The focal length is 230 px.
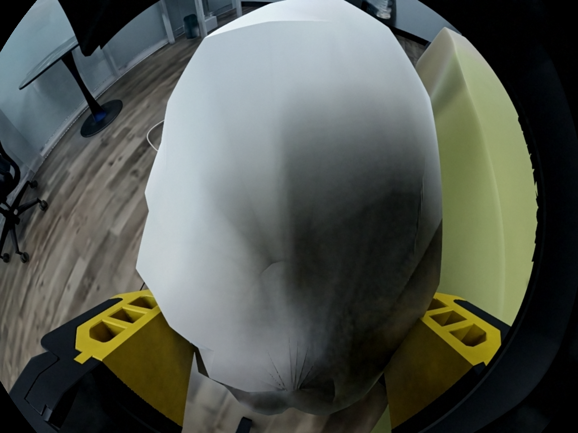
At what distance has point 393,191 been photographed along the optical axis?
34 mm

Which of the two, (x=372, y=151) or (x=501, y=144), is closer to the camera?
(x=372, y=151)

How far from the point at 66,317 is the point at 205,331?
1.39 meters

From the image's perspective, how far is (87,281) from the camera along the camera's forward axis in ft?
2.61

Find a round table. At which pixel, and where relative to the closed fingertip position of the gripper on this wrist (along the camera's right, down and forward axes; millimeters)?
[97, 129], offset (-1462, -699, 1137)

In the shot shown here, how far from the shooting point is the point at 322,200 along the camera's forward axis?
0.131ft

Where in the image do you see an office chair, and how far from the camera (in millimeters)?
[41, 205], 902 millimeters

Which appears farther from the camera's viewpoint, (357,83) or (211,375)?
(211,375)

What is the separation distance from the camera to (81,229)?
908mm

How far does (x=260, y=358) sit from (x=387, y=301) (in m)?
0.04

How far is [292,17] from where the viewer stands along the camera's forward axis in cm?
2.7

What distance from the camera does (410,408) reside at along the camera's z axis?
1.97 inches

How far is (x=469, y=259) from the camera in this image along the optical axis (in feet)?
0.60

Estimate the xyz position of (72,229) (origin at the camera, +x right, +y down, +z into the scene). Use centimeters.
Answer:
(-124.7, 7.4, 90.3)

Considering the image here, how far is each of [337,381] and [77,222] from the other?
1508mm

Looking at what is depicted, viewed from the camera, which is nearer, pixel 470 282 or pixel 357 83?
pixel 357 83

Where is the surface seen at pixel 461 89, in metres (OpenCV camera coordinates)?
(0.309, -0.228, 0.282)

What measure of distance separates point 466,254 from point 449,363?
0.696 ft

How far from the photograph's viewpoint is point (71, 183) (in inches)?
40.70
